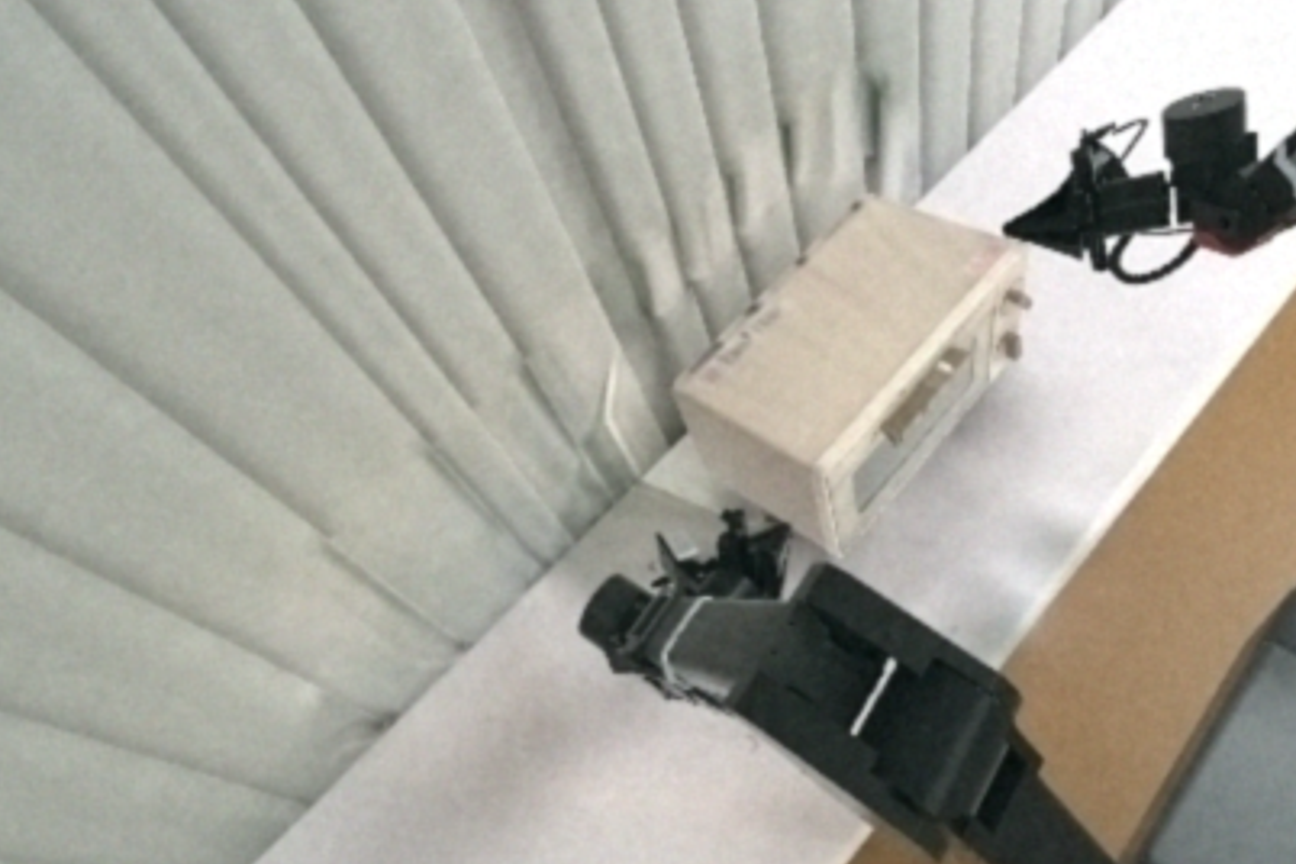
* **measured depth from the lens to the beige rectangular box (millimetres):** 774
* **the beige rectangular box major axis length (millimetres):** 389
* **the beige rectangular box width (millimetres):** 269
